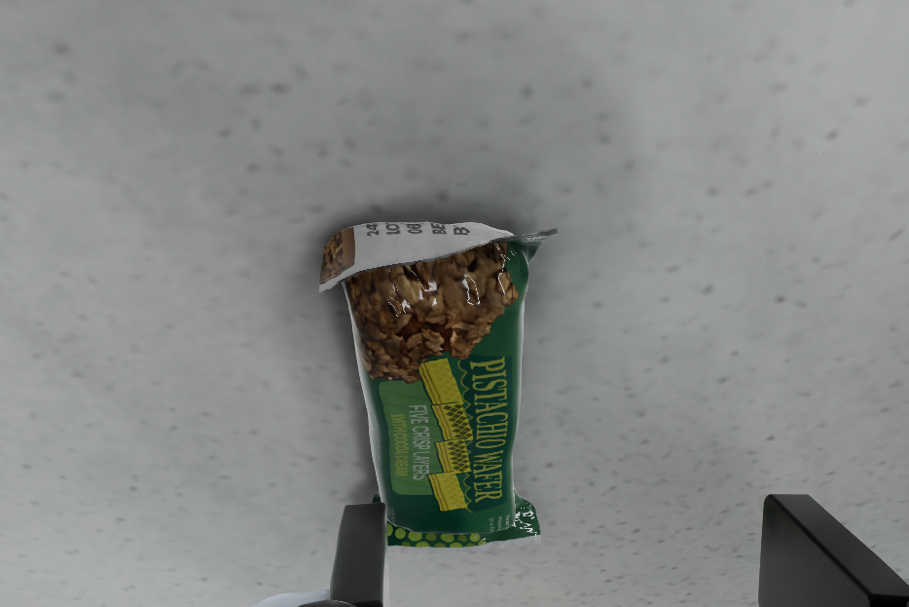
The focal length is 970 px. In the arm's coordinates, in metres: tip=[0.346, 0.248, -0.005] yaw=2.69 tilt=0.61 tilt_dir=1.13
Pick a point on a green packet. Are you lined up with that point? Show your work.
Green packet: pixel (433, 481)
Going straight down, the gripper lands at: (516, 244)
Gap right in the picture ~ -0.019 m
Gap up in the picture ~ -0.079 m
Picture right, in the arm's axes = (cos(yaw), sin(yaw)) = (cos(2.69), sin(2.69)) = (-0.900, 0.436)
Picture up, in the arm's axes = (-sin(yaw), cos(yaw)) = (-0.436, -0.900)
Move = gap right * picture right + gap up * picture up = -0.019 * (-0.900, 0.436) + (-0.079) * (-0.436, -0.900) = (0.052, 0.063) m
Goal = tip + move = (0.346, 0.248) + (0.052, 0.063) = (0.398, 0.311) m
Distance to move = sqrt(0.052**2 + 0.063**2) = 0.082 m
Lined up (within 0.02 m)? 0.082 >= 0.02, so no
